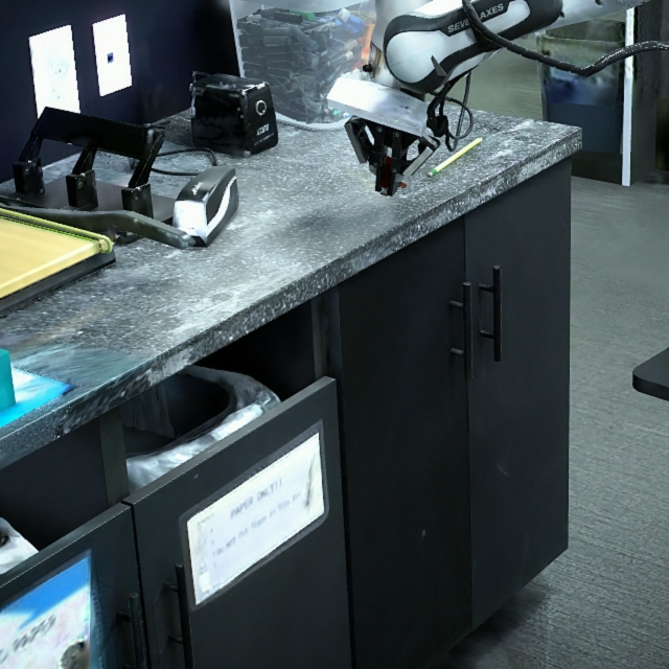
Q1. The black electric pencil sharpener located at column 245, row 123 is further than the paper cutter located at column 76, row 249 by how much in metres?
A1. Around 0.43 m, I think.

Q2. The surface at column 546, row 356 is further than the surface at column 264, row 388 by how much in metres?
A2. Around 0.47 m, I think.

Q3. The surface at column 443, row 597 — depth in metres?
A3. Its depth is about 2.76 m.

